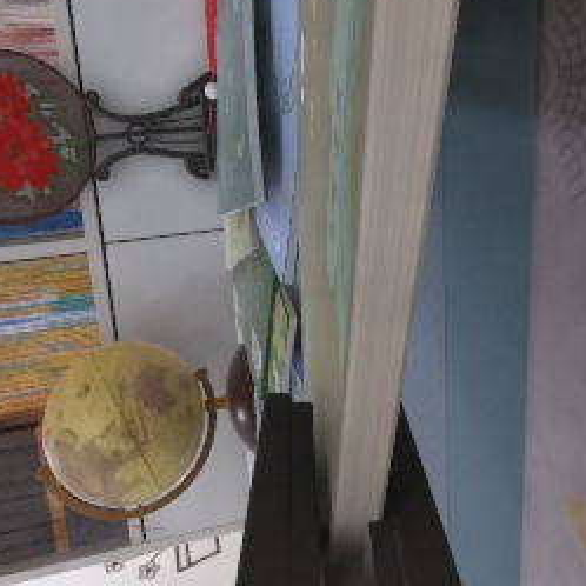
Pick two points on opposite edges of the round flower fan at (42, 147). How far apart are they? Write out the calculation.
Physical size: about 20.6 cm
Edge pixels: (10, 225), (70, 80)
Size in pixels = sqrt((70 - 10)^2 + (225 - 80)^2) = 157 px
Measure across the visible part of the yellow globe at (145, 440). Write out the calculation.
Physical size: about 21.3 cm
Edge pixels: (145, 341), (145, 514)
Size in pixels = 514 - 341 = 173 px
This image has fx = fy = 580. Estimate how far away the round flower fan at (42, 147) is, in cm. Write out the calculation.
Distance = focal length * physical size / size in pixels = 580 * 20.6 / 157 = 76.1 cm
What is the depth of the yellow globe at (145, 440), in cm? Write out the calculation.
Distance = focal length * physical size / size in pixels = 580 * 21.3 / 173 = 71.4 cm
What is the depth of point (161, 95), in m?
0.797
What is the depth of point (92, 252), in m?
0.821
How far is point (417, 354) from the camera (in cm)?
23.3
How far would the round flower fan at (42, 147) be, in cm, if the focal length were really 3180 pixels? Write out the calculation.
Distance = focal length * physical size / size in pixels = 3180 * 20.6 / 157 = 417.2 cm
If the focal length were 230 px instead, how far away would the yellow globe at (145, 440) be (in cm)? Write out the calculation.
Distance = focal length * physical size / size in pixels = 230 * 21.3 / 173 = 28.3 cm
